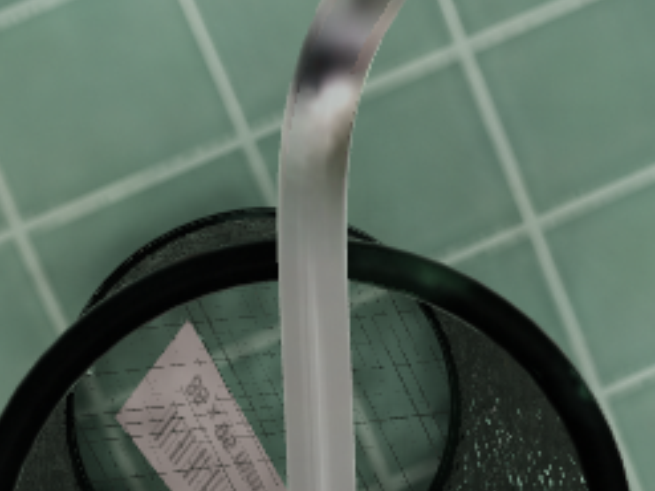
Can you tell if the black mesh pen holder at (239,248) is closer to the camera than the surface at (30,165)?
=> yep
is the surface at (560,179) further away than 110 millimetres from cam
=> yep
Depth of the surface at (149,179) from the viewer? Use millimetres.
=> ~262 millimetres
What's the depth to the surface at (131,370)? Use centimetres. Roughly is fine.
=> ~26 centimetres
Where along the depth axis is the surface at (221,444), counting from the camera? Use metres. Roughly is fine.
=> ~0.27 metres
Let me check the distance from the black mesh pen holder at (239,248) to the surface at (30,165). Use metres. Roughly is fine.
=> ~0.10 metres
